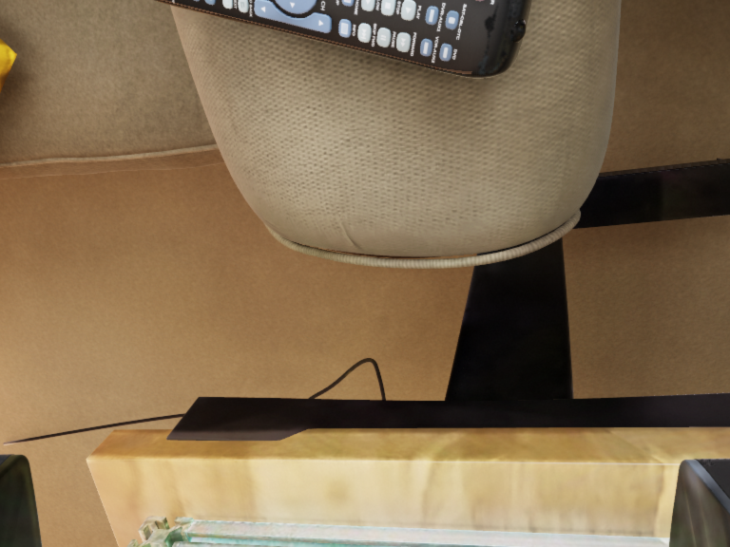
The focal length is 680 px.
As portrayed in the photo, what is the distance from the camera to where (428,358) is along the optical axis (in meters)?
1.259

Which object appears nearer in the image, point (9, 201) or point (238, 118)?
point (238, 118)

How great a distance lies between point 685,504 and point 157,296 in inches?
52.46

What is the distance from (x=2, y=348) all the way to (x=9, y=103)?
92.9 centimetres

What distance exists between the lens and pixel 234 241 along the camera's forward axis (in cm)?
125.1

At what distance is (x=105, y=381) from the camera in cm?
146.8

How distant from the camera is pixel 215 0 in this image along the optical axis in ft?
1.085

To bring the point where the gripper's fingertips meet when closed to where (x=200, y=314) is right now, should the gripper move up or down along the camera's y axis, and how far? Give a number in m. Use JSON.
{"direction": "down", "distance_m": 0.050}

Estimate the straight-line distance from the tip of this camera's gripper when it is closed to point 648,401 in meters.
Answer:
0.394

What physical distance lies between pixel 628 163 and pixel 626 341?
31.0cm

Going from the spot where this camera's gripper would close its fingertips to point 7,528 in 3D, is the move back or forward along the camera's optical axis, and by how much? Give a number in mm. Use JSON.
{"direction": "back", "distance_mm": 21}

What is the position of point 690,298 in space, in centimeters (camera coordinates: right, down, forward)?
(52.6, 4.1, 109.9)

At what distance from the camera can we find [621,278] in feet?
3.647

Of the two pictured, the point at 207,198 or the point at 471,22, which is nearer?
the point at 471,22

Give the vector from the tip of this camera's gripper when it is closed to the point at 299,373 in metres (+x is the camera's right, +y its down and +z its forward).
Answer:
(-0.126, 0.166, 1.236)

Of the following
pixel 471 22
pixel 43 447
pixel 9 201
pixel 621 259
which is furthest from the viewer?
pixel 43 447

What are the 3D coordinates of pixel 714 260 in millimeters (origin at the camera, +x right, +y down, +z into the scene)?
(547, -20, 1065)

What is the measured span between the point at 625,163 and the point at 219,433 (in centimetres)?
78.9

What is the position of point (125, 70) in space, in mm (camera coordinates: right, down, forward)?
(-235, -200, 677)

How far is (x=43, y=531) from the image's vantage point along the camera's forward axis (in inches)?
68.18

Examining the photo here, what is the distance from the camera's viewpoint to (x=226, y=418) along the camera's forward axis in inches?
20.17

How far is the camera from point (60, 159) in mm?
762

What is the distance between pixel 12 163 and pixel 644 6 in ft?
2.763

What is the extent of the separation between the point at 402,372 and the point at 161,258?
0.506 m

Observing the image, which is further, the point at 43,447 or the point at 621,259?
the point at 43,447

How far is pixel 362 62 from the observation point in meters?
0.347

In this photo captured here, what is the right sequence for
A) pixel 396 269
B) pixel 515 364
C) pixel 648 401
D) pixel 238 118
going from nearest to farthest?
pixel 238 118
pixel 648 401
pixel 515 364
pixel 396 269
